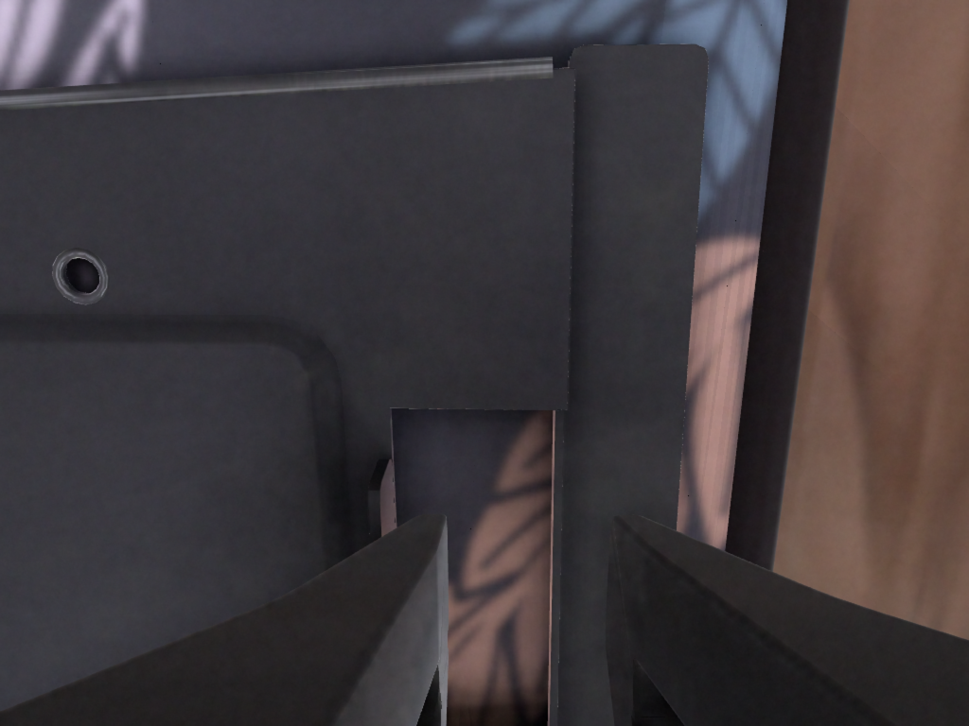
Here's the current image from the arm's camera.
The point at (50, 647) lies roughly 5.6 centimeters from the fingertips.
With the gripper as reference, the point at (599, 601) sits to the right.
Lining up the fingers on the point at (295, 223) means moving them 2.2 centimeters to the left and 3.2 centimeters up.
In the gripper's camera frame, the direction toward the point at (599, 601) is down.
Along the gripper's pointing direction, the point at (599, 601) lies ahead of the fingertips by 2.4 centimeters.
